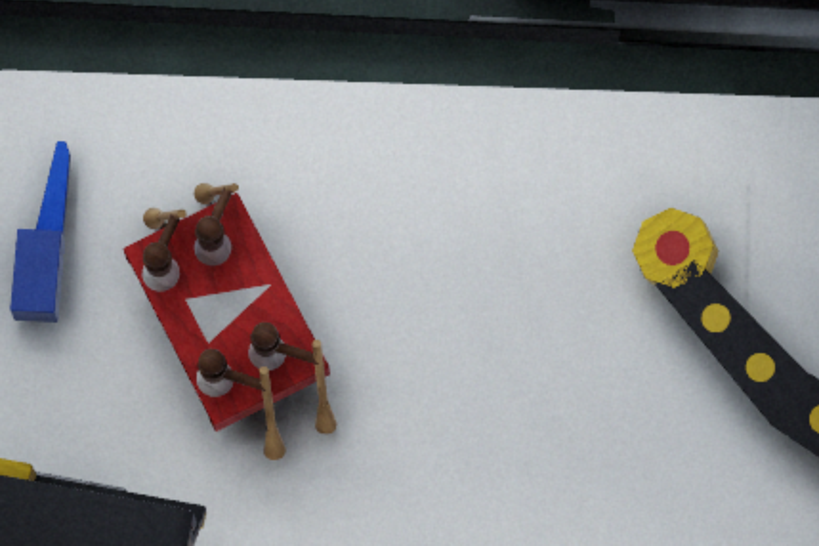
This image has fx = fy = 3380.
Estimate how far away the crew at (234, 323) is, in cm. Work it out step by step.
Real size ≈ 4.0 cm
Endpoints: (176, 353), (292, 294)
Size in the image = √((292 − 176)² + (353 − 294)²) = 130 px
Depth = focal length × real size / size in the image = 3380 × 4.0 / 130 = 104.0 cm
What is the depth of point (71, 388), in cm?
106.7
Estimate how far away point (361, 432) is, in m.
1.064
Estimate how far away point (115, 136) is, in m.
1.092
